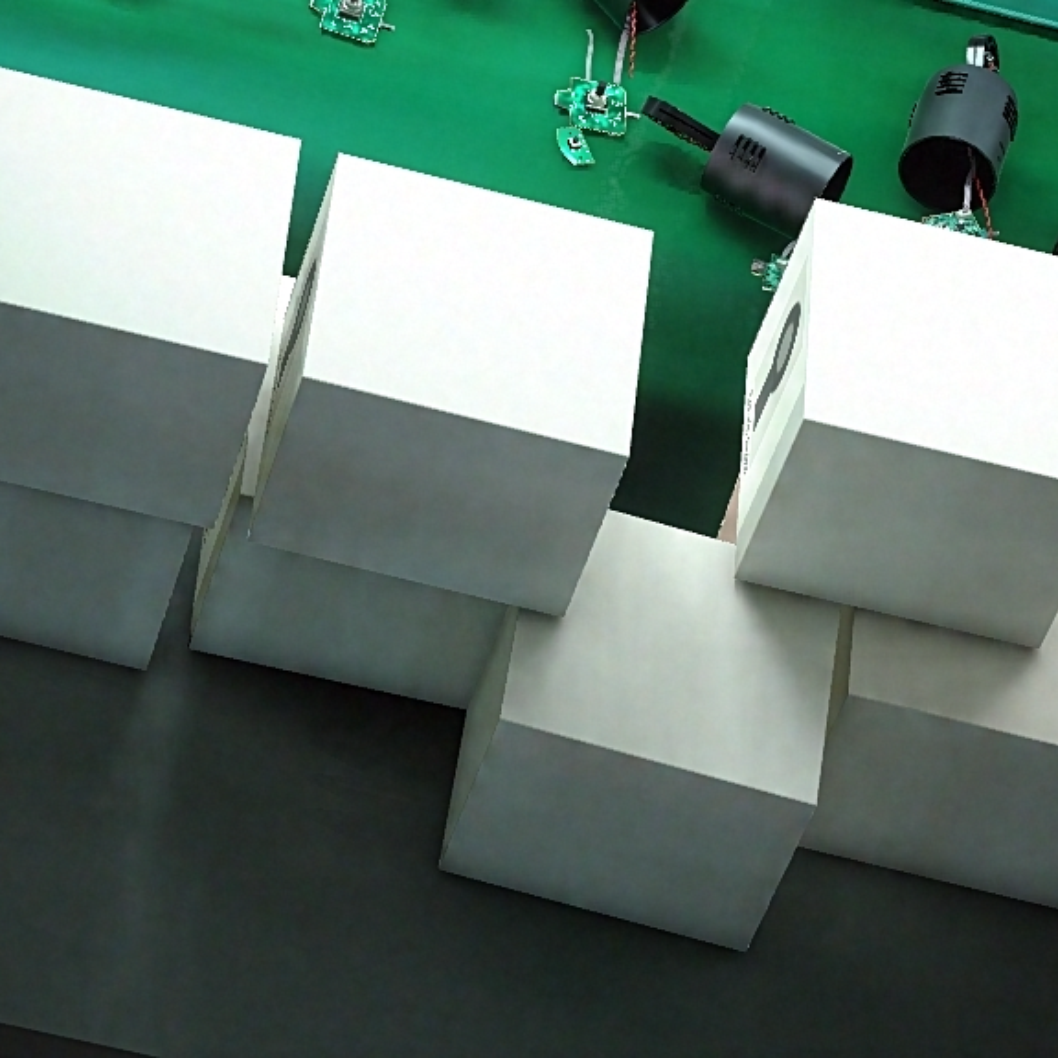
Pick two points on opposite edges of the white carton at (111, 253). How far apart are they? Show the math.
True span ≈ 19.0 cm
Endpoints: (56, 493), (146, 102)
Span in the image = √((146 − 56)² + (493 − 102)²) = 401 px
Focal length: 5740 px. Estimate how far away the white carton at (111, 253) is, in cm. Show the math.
Distance from the camera = focal length × true span ÷ span in the image = 5740 × 19.0 ÷ 401 = 272.0 cm
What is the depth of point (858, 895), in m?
2.833
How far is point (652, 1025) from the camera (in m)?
2.746
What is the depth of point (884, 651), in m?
2.779
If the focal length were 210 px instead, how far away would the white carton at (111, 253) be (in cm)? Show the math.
Distance from the camera = focal length × true span ÷ span in the image = 210 × 19.0 ÷ 401 = 10.0 cm
